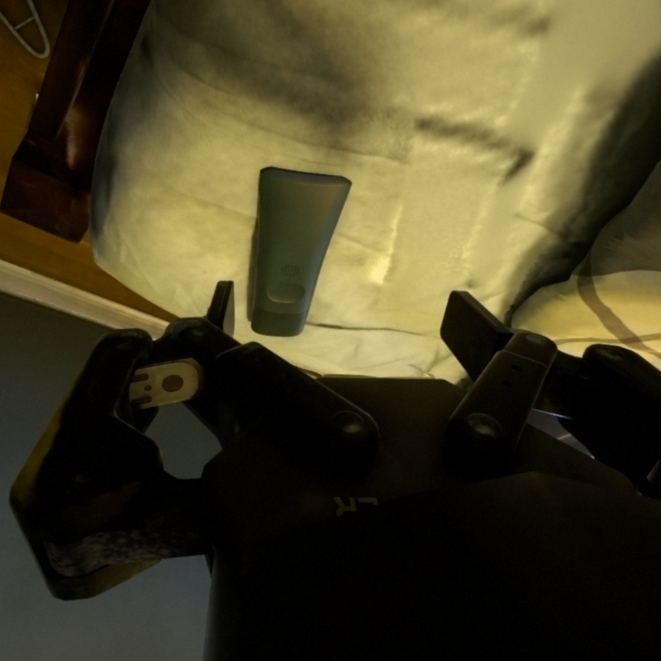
**How far should I advance the hand so its fingertips are level with the green remote at (285,205) (inches)?**
about 2.8 in

**Measure the sideways offset of the green remote at (285,205) from the jaws. Use inches.**
0.8 in to the left

**Break down the path from the hand to the surface at (362,123) into its three gripper-frame parts. Use inches.**
0.6 in to the right; 2.6 in up; 2.0 in forward

**Would you say the surface at (266,232) is less than 1.7 in from the gripper's fingertips?**
nope

